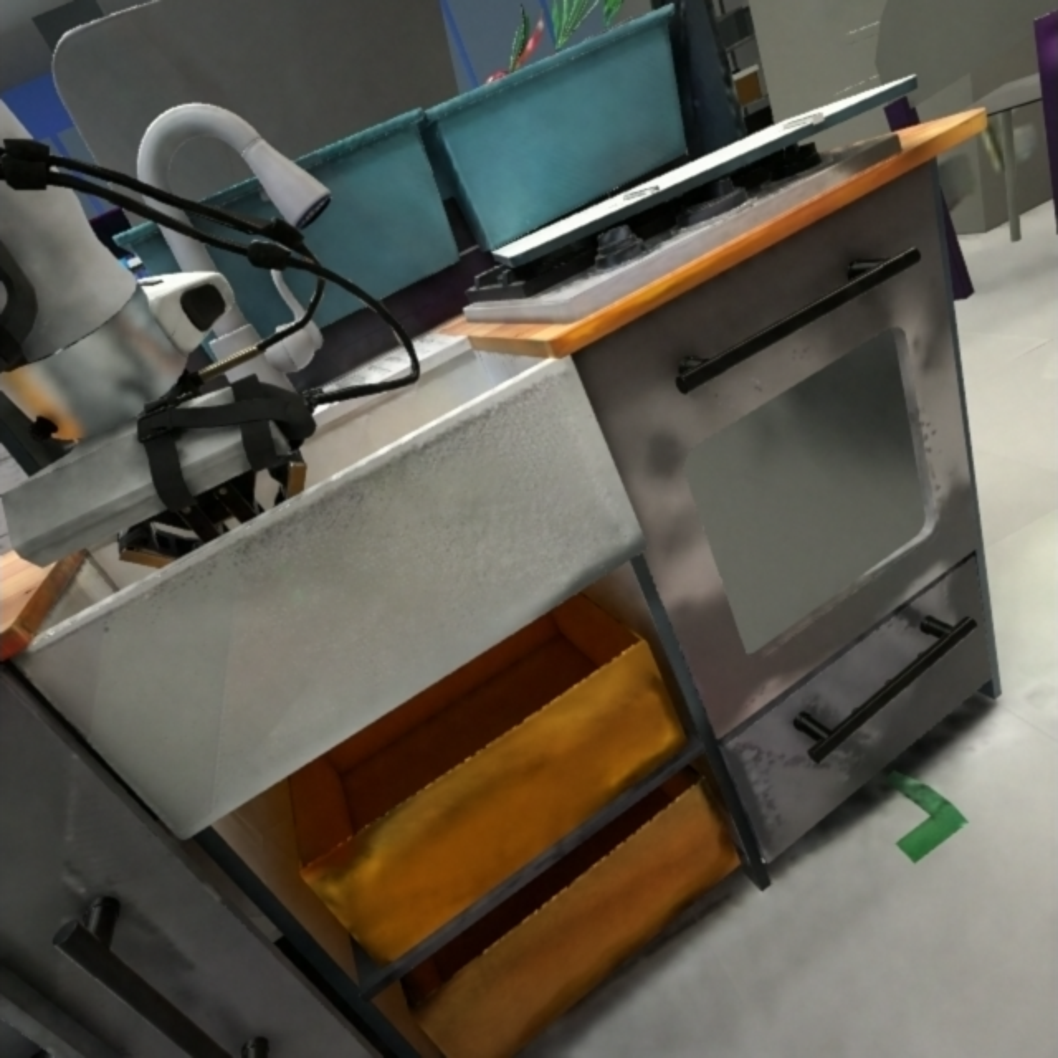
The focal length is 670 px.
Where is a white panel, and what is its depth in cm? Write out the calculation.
Location: (658, 190)
Endpoints: (499, 261), (915, 75)
Size in the image = sqrt((915 - 499)^2 + (261 - 75)^2) = 456 px
Physical size ≈ 29.6 cm
Distance from the camera = focal length * physical size / size in the image = 670 * 29.6 / 456 = 43.5 cm
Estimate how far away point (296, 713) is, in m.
0.41
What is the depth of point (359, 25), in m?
0.86
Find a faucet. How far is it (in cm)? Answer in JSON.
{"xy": [176, 131], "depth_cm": 46.2}
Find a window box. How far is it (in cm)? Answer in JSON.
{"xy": [600, 106], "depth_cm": 62.0}
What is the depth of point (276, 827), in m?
0.53
